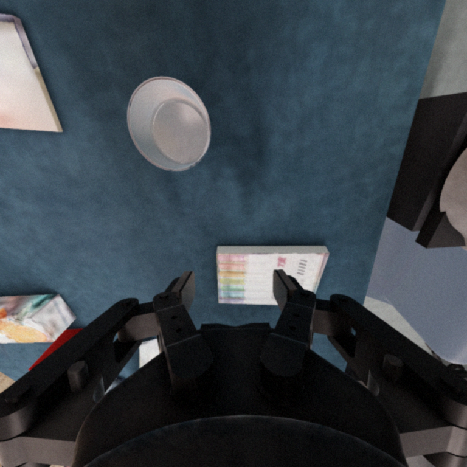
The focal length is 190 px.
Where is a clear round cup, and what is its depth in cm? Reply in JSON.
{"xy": [171, 137], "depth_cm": 17.7}
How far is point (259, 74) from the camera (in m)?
0.155
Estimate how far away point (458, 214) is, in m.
0.194
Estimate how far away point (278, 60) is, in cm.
15.1
